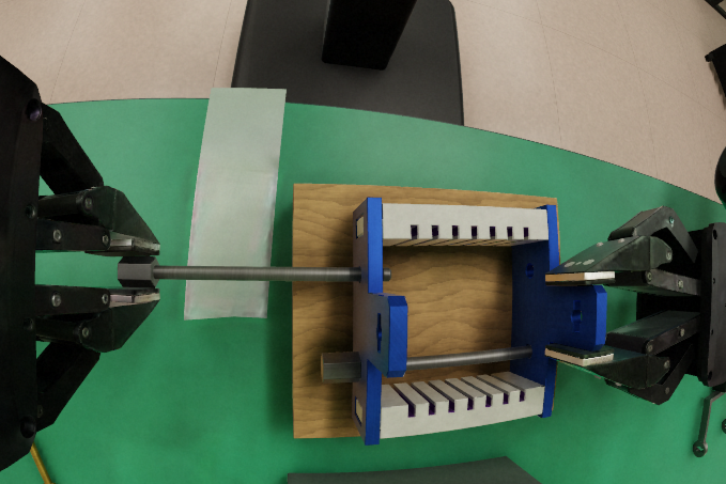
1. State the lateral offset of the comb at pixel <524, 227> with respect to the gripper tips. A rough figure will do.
Right: 7 inches.
